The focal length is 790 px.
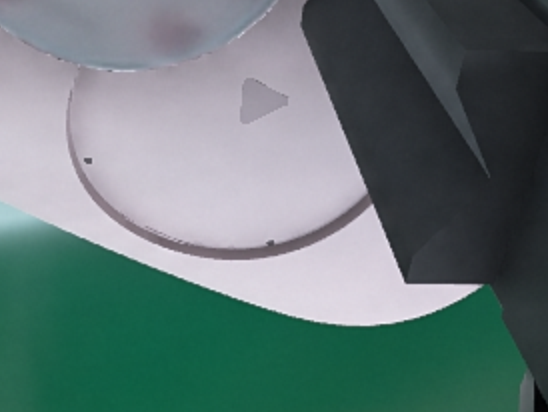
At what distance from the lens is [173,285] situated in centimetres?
20.2

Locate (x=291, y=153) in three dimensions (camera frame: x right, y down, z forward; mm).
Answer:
(3, -9, 141)

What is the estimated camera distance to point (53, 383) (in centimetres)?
21.9

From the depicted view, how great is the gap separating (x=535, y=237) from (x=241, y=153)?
82 millimetres

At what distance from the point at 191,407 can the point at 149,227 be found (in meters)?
0.101

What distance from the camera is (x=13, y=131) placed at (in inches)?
5.10

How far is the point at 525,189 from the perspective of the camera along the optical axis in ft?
0.207

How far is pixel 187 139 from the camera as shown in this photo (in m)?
0.136

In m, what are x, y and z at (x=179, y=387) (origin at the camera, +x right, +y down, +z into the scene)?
(-0.028, 0.053, 0.228)

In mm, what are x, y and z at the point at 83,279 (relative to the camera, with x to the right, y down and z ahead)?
(-49, 19, 196)

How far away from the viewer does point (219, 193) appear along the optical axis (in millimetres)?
145

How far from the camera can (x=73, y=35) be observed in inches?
4.23

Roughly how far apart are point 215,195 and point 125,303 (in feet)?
0.232

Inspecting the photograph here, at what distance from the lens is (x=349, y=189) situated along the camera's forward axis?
150mm

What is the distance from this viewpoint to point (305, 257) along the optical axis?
0.156m

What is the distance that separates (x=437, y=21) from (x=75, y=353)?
0.574 ft

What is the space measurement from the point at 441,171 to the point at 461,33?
0.045 ft
